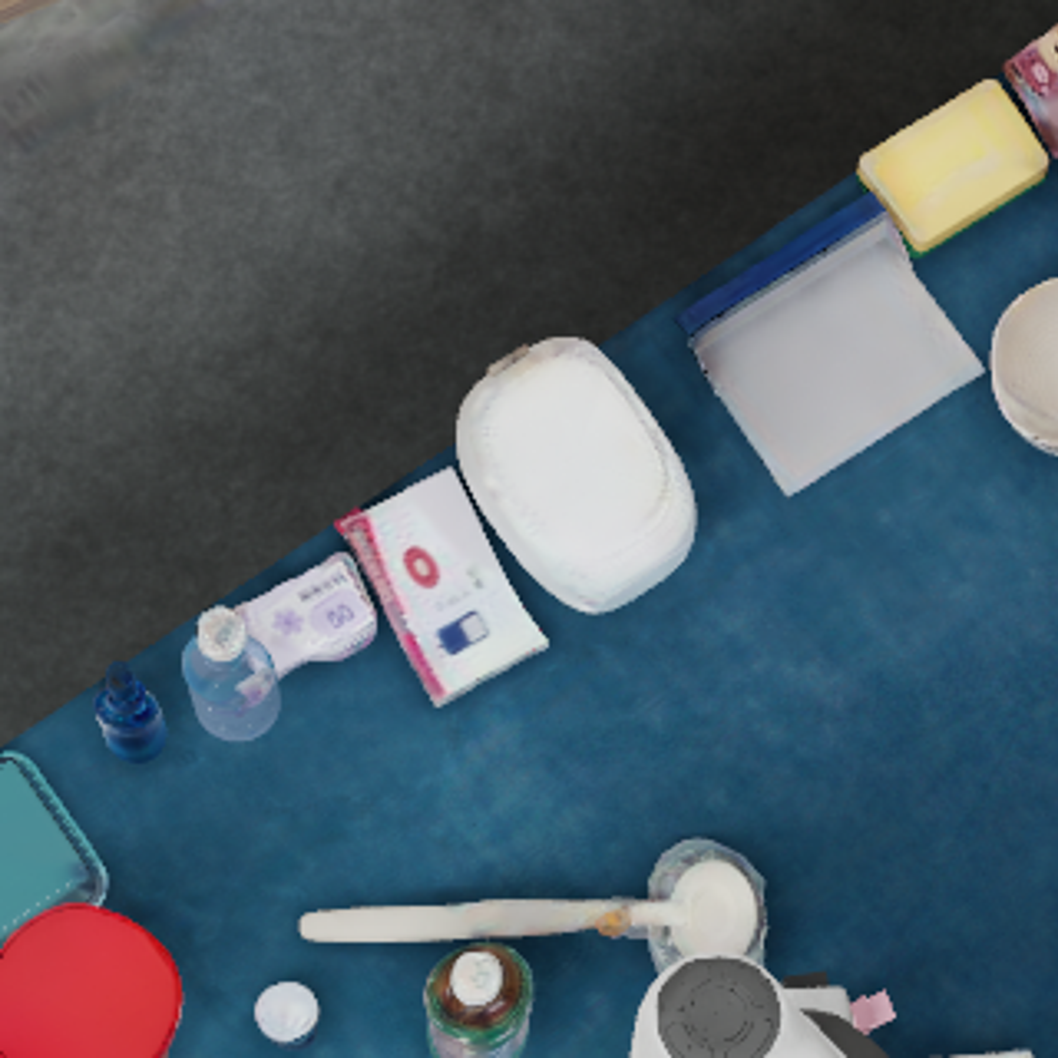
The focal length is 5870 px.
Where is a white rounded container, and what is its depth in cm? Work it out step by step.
Location: (560, 504)
Edges: (498, 360), (650, 588)
Apparent span = sqrt((650 - 498)^2 + (588 - 360)^2) = 274 px
Real span: about 17.2 cm
Depth = focal length * real span / apparent span = 5870 * 17.2 / 274 = 368.5 cm
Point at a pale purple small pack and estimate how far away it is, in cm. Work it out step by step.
Location: (335, 606)
Edges: (290, 581), (332, 660)
Apparent span = sqrt((332 - 290)^2 + (660 - 581)^2) = 89 px
Real span: about 5.7 cm
Depth = focal length * real span / apparent span = 5870 * 5.7 / 89 = 375.9 cm
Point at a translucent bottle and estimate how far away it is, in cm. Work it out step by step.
Location: (236, 692)
Edges: (188, 691), (277, 686)
Apparent span = sqrt((277 - 188)^2 + (691 - 686)^2) = 89 px
Real span: about 5.7 cm
Depth = focal length * real span / apparent span = 5870 * 5.7 / 89 = 375.9 cm
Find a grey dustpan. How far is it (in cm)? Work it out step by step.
Location: (851, 371)
Edges: (727, 409), (921, 284)
Apparent span = sqrt((921 - 727)^2 + (409 - 284)^2) = 231 px
Real span: about 15.3 cm
Depth = focal length * real span / apparent span = 5870 * 15.3 / 231 = 388.8 cm
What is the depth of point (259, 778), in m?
3.730
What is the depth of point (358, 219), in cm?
461.9
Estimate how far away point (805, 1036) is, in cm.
324.3
